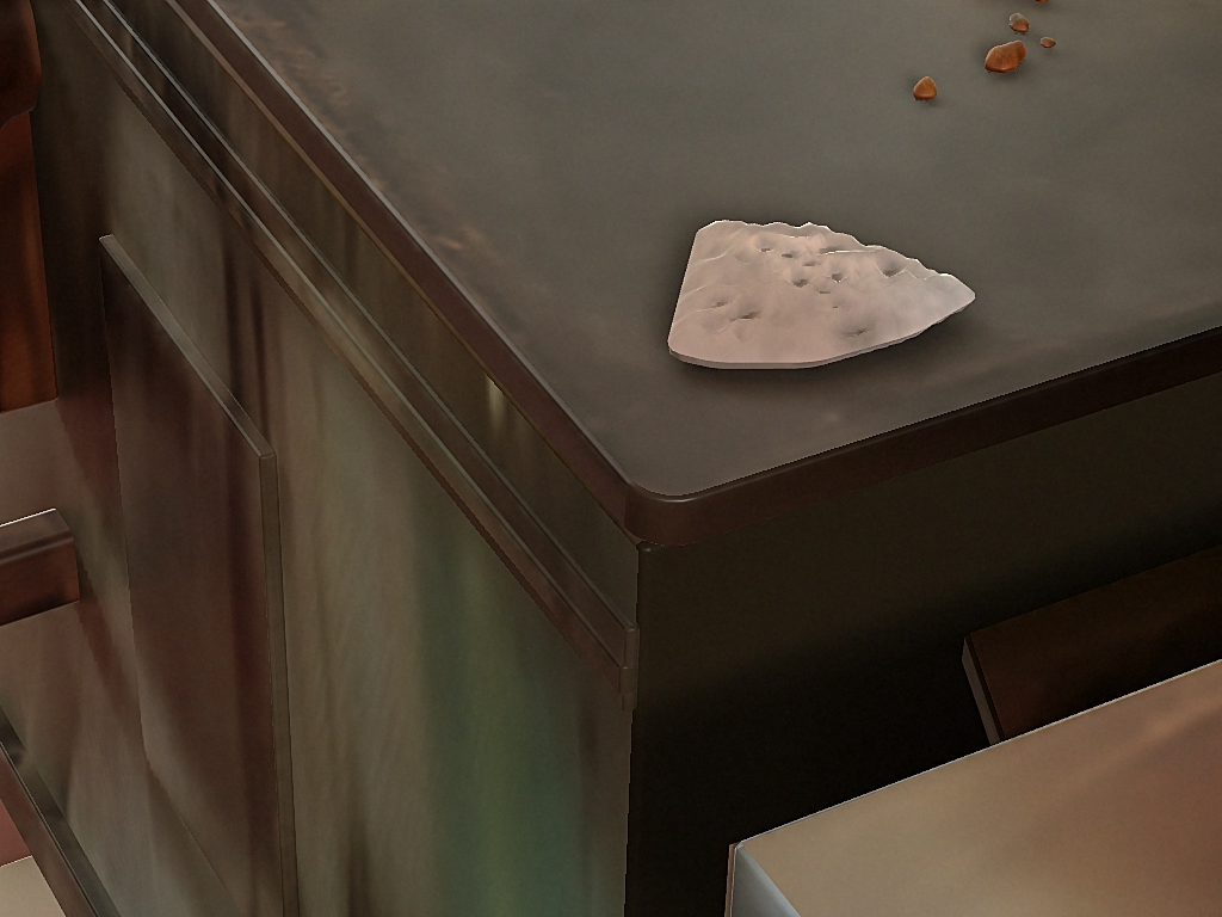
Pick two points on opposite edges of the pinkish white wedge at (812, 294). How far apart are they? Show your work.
Real size ≈ 5.8 cm
Edges: (680, 294), (974, 294)
Size in the image = 974 - 680 = 294 px
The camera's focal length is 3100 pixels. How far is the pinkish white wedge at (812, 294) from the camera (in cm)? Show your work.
Depth = focal length * real size / size in the image = 3100 * 5.8 / 294 = 61.2 cm
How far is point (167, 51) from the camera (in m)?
0.748
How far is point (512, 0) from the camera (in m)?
0.717
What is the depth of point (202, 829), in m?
0.907
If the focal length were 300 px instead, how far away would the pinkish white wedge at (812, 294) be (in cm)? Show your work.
Depth = focal length * real size / size in the image = 300 * 5.8 / 294 = 5.9 cm
